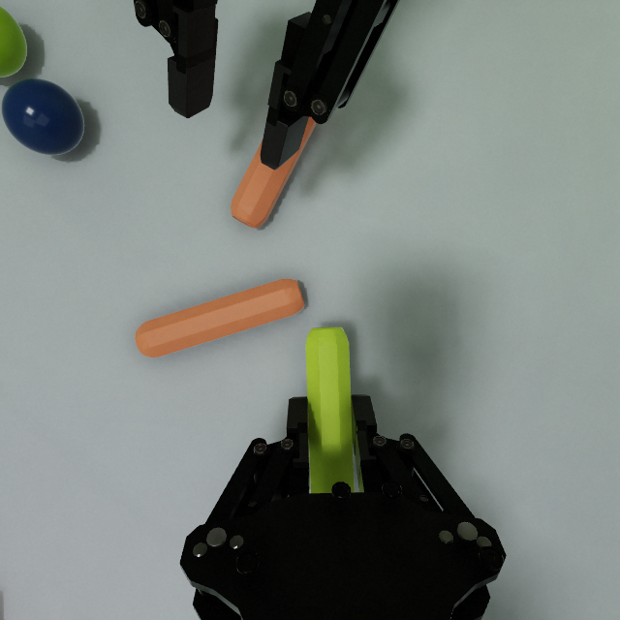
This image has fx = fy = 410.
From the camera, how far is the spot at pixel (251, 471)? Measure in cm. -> 14.4 cm
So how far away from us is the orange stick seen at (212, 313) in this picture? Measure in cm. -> 19.8 cm
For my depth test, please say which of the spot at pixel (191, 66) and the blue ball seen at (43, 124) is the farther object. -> the blue ball seen at (43, 124)
